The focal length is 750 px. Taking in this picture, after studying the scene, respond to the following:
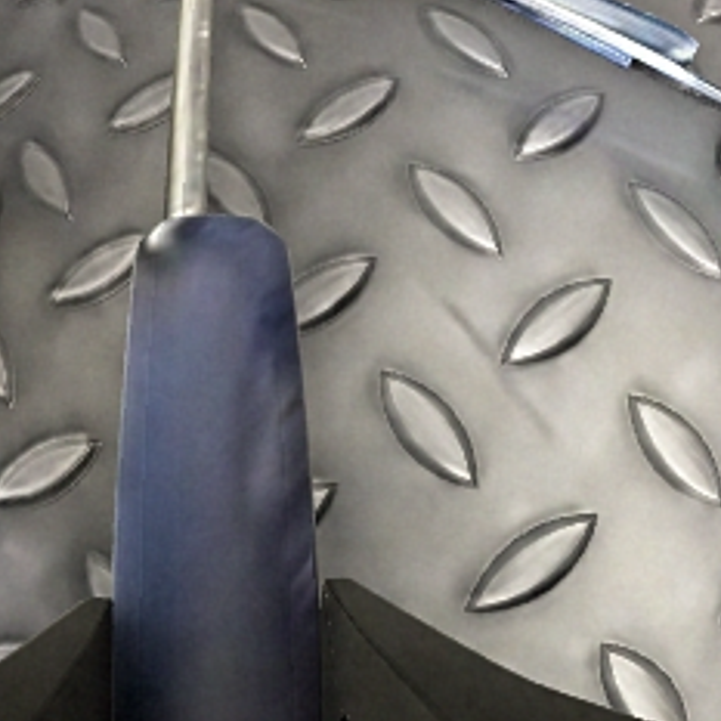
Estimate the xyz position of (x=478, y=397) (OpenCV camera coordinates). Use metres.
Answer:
(0.022, 0.007, 0.141)

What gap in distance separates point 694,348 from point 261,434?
101mm

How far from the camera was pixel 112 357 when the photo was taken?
14.9 centimetres

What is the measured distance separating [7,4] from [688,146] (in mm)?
193

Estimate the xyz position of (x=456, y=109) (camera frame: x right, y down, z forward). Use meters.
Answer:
(0.023, -0.055, 0.160)

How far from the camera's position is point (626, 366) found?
5.52 inches

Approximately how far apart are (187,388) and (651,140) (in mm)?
126

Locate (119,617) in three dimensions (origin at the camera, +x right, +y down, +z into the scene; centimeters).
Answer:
(-2.3, 2.6, 6.9)

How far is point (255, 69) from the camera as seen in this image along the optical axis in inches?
6.64

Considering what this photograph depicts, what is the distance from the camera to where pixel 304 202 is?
15.6 centimetres

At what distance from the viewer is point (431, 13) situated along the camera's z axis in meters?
0.17

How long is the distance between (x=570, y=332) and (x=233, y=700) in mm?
99

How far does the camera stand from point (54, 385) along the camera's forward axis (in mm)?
148

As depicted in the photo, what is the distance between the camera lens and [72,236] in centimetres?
15.9

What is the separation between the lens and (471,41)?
164 millimetres

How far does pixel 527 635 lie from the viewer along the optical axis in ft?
0.42
